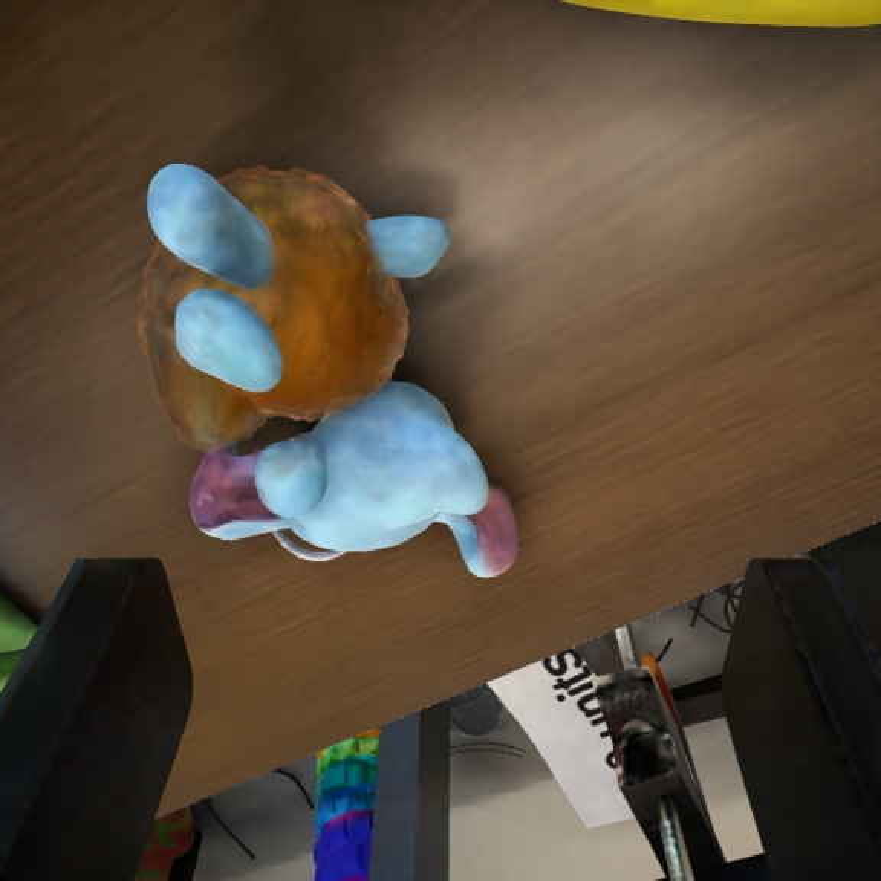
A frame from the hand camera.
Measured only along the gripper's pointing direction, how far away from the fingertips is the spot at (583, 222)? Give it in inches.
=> Roughly 3.5 in ahead of the tips.
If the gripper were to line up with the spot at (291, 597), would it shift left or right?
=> Left, no doubt.
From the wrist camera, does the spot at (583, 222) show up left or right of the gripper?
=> It's right for the spot at (583, 222).
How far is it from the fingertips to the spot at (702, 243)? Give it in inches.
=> Distance is 4.0 in.
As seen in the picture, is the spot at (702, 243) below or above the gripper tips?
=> In the picture, the spot at (702, 243) is above the gripper tips.
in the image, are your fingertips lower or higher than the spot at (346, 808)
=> The fingertips are higher in the image.
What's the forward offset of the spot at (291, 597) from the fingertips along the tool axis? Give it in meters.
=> About 0.091 m.
